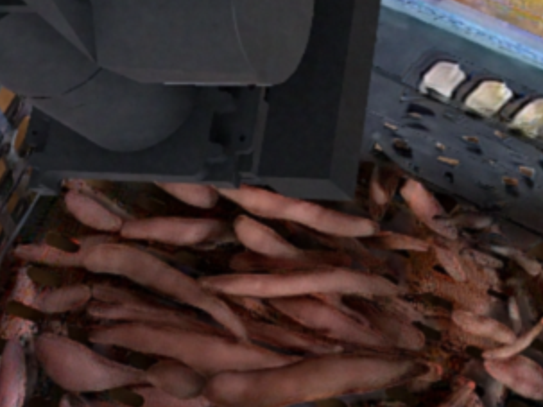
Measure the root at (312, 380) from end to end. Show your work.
Physical size ≈ 12.8 cm
Edge pixels: (204, 397), (423, 364)
Size in the image = √((423 − 204)² + (397 − 364)²) = 221 px
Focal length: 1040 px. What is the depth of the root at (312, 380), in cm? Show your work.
Depth = focal length × physical size / size in the image = 1040 × 12.8 / 221 = 60.2 cm
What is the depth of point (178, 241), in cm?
66.8
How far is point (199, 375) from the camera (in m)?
0.623
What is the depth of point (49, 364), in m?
0.620
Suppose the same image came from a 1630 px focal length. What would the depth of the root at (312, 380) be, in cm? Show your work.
Depth = focal length × physical size / size in the image = 1630 × 12.8 / 221 = 94.4 cm
